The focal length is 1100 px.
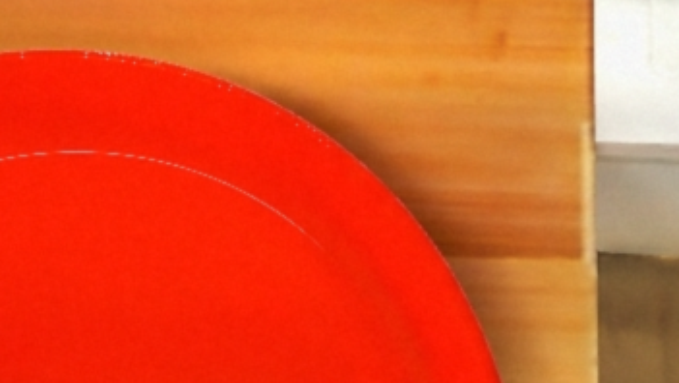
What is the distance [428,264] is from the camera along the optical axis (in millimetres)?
205

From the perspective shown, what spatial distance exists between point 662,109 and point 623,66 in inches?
0.49

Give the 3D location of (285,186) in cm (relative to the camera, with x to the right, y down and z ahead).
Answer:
(-1.1, -0.1, 22.7)

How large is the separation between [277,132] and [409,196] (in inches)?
1.25

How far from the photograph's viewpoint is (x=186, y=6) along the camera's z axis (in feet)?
0.81

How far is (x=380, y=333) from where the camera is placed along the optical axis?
22.0 centimetres

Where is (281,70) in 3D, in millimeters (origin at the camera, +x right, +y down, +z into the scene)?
(-12, -26, 240)

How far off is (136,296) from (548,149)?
0.294ft

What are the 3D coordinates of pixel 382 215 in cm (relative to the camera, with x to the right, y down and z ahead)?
(0.8, 0.5, 21.1)

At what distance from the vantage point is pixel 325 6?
0.24 meters

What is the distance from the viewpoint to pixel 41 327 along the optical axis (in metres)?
0.23

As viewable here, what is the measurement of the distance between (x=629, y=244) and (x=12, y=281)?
0.17m

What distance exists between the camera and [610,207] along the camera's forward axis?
0.918 ft

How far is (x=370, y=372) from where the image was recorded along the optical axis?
0.717 feet

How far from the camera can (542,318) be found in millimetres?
220

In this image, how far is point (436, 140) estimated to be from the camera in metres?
0.23
